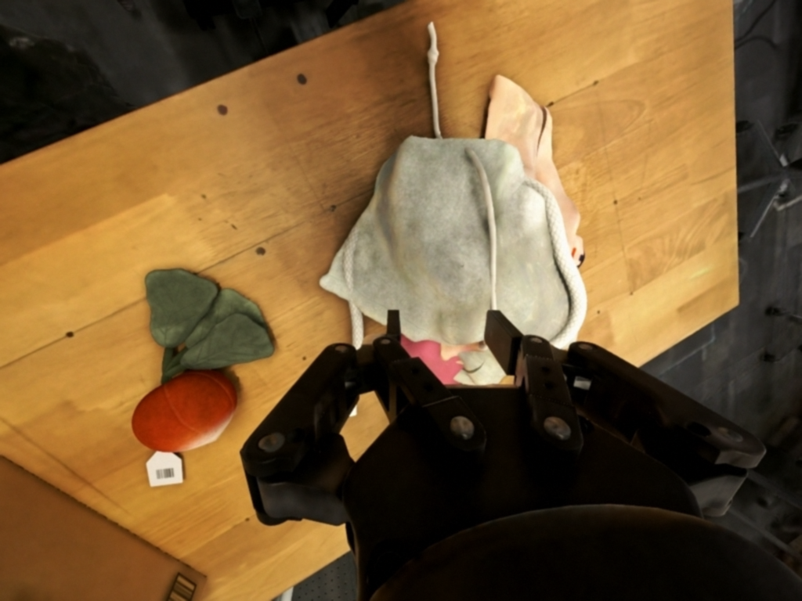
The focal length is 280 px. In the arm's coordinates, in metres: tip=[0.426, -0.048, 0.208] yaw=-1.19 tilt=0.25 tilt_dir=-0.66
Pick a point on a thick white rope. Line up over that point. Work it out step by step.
Thick white rope: at (557, 235)
Spot straight below the gripper: (391, 280)
Gap right in the picture ≈ 0.142 m
Gap up in the picture ≈ 0.052 m
Picture right, in the arm's axes = (cos(yaw), sin(yaw)) = (cos(-1.19), sin(-1.19)) = (0.372, -0.928)
Picture up, in the arm's axes = (-sin(yaw), cos(yaw)) = (0.928, 0.372)
Move = gap right × picture right + gap up × picture up = 0.142 × (0.372, -0.928) + 0.052 × (0.928, 0.372) = (0.101, -0.112) m
New position = tip + move = (0.426, -0.048) + (0.101, -0.112) = (0.527, -0.160) m
Length of the move = √(0.101² + (-0.112)²) = 0.151 m
Already lined up (within 0.02 m)? 0.151 ≥ 0.02, so no
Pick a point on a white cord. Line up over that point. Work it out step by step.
White cord: at (493, 307)
Spot straight below the gripper: (391, 280)
Gap right in the picture ≈ 0.082 m
Gap up in the picture ≈ -0.014 m
Picture right, in the arm's axes = (cos(yaw), sin(yaw)) = (cos(-1.19), sin(-1.19)) = (0.372, -0.928)
Picture up, in the arm's axes = (-sin(yaw), cos(yaw)) = (0.928, 0.372)
Move = gap right × picture right + gap up × picture up = 0.082 × (0.372, -0.928) + (-0.014) × (0.928, 0.372) = (0.018, -0.081) m
New position = tip + move = (0.426, -0.048) + (0.018, -0.081) = (0.444, -0.129) m
Length of the move = √(0.018² + (-0.081)²) = 0.083 m
Already lined up (within 0.02 m)? 0.083 ≥ 0.02, so no
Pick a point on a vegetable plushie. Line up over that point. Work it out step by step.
Vegetable plushie: at (179, 300)
Spot straight below the gripper: (391, 280)
Gap right in the picture ≈ -0.215 m
Gap up in the picture ≈ -0.015 m
Picture right, in the arm's axes = (cos(yaw), sin(yaw)) = (cos(-1.19), sin(-1.19)) = (0.372, -0.928)
Picture up, in the arm's axes = (-sin(yaw), cos(yaw)) = (0.928, 0.372)
Move = gap right × picture right + gap up × picture up = -0.215 × (0.372, -0.928) + (-0.015) × (0.928, 0.372) = (-0.094, 0.194) m
New position = tip + move = (0.426, -0.048) + (-0.094, 0.194) = (0.332, 0.146) m
Length of the move = √((-0.094)² + 0.194²) = 0.216 m
Already lined up (within 0.02 m)? 0.216 ≥ 0.02, so no
